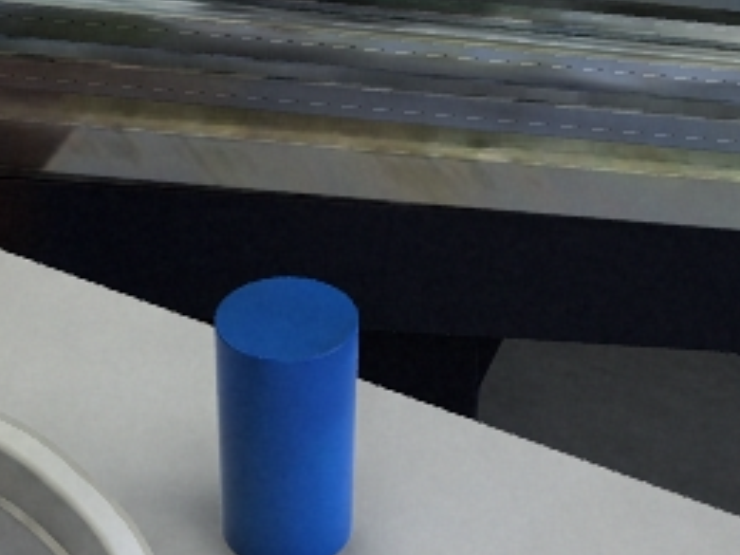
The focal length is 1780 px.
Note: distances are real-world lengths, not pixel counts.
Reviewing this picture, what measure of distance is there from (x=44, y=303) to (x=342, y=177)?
23.8 centimetres

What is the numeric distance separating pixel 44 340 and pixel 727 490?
130.6cm

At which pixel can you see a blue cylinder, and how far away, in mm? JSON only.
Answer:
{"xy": [288, 513], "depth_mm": 380}

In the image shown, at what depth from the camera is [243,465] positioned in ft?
1.232

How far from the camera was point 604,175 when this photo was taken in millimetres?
678

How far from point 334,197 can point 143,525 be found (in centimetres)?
31.3

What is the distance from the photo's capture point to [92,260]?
73.1cm

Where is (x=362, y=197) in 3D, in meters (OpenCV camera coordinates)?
(-0.003, -0.031, 0.692)

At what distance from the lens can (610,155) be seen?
0.685 m

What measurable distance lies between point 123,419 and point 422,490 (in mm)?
75

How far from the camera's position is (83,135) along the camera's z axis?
2.263 ft

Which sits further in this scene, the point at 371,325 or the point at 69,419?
the point at 371,325

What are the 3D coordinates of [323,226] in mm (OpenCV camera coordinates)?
(-18, -20, 708)

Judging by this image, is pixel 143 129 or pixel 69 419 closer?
pixel 69 419

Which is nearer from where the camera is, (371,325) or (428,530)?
(428,530)

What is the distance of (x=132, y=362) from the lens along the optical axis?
44.8 cm

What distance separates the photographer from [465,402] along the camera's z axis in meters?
0.770

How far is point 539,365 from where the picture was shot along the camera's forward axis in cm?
181.9
